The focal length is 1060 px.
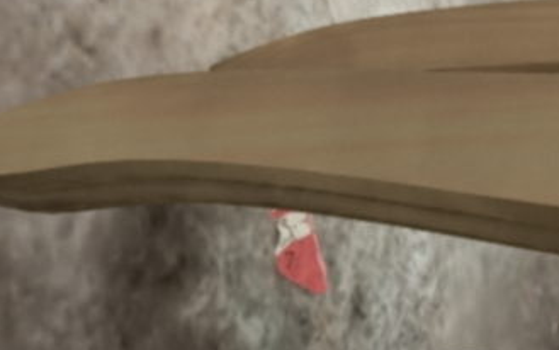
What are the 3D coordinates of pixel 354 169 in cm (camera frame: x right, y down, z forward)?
(2.2, -0.2, 32.0)

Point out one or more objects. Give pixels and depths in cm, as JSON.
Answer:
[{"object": "red white scrap", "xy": [311, 270], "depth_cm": 66.3}]

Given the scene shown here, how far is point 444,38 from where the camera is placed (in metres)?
0.490

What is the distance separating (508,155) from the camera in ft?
0.960

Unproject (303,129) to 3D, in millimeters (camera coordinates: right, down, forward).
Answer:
(8, -14, 339)

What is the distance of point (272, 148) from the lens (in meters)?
0.343

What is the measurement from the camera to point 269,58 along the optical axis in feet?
1.830

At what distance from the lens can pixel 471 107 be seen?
0.307 metres

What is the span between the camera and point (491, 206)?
291 mm

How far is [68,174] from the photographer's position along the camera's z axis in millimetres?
398

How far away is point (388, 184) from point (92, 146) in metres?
0.131

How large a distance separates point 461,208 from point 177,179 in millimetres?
114

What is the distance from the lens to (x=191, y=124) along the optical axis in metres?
0.369
